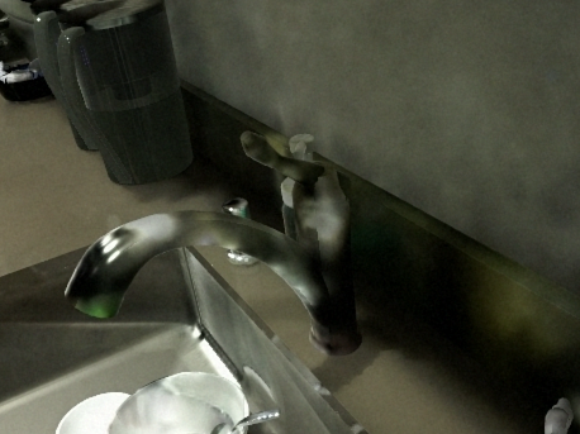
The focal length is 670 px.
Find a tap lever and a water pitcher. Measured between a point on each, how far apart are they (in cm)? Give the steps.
Tap lever: at (289, 166), depth ≈ 54.2 cm
Water pitcher: at (146, 149), depth ≈ 100.1 cm
Difference in the image plane ≈ 21.3 cm
Depth difference = 100.1 - 54.2 = 45.9 cm
Straight-line distance = √(difference in the image plane² + depth difference²) = √(21.3² + 45.9²) = 50.6 cm
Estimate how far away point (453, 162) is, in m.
0.563
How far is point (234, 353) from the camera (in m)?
0.880
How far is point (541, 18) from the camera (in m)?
0.433
